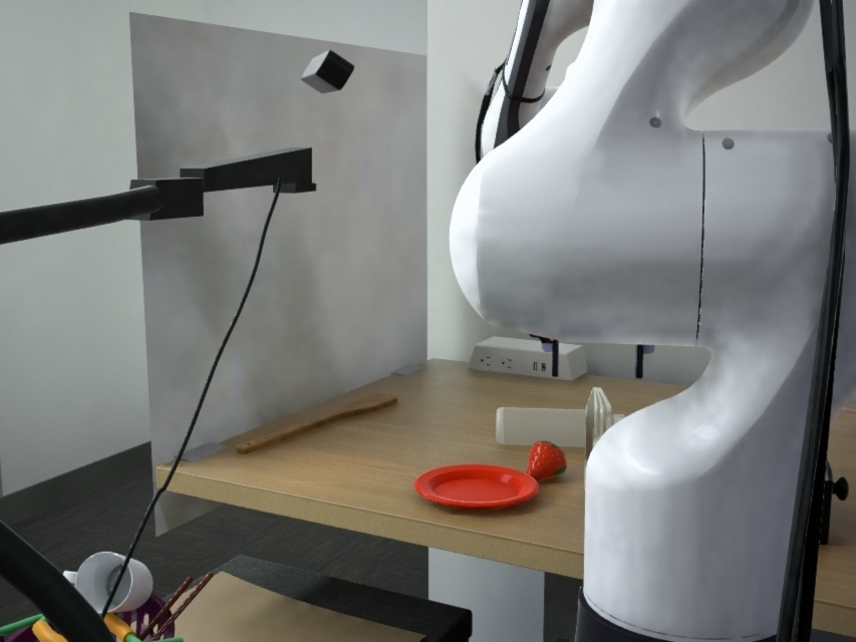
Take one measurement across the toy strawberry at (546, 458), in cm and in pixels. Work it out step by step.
True size: about 4.4 cm
Edge pixels: (546, 440), (546, 479)
Size in the image = 479 - 440 = 39 px
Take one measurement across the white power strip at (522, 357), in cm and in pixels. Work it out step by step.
True size: about 19.6 cm
Edge pixels: (471, 352), (586, 364)
Size in the image = sqrt((586 - 471)^2 + (364 - 352)^2) = 116 px
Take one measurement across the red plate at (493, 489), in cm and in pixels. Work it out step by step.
True size: about 13.6 cm
Edge pixels: (414, 487), (538, 487)
Size in the image = 538 - 414 = 124 px
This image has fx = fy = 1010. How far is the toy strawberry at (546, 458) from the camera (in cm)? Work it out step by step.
Depth = focal length * true size / size in the image = 1010 * 4.4 / 39 = 113.9 cm
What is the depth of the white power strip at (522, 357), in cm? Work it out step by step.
Depth = focal length * true size / size in the image = 1010 * 19.6 / 116 = 170.7 cm
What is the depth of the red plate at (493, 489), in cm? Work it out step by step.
Depth = focal length * true size / size in the image = 1010 * 13.6 / 124 = 110.8 cm
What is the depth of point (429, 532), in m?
1.061
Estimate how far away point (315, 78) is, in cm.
106.2
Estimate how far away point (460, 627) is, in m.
1.286
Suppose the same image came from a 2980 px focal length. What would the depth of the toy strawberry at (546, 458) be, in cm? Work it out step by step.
Depth = focal length * true size / size in the image = 2980 * 4.4 / 39 = 336.2 cm
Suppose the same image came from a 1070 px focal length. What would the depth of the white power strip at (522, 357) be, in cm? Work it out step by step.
Depth = focal length * true size / size in the image = 1070 * 19.6 / 116 = 180.8 cm
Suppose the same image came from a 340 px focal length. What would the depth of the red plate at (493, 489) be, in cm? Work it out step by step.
Depth = focal length * true size / size in the image = 340 * 13.6 / 124 = 37.3 cm
